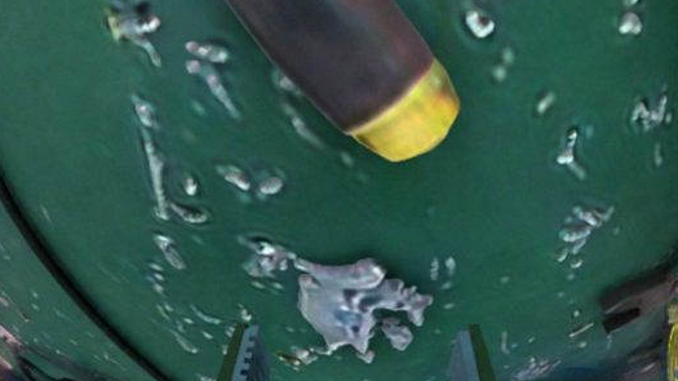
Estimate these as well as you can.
| the dark cutters separation from fingertips | 0.128m. |
| pixel (80,306) distance from viewpoint | 0.141m. |
| hand lateral shift for pixel (80,306) | Left: 0.142m. |
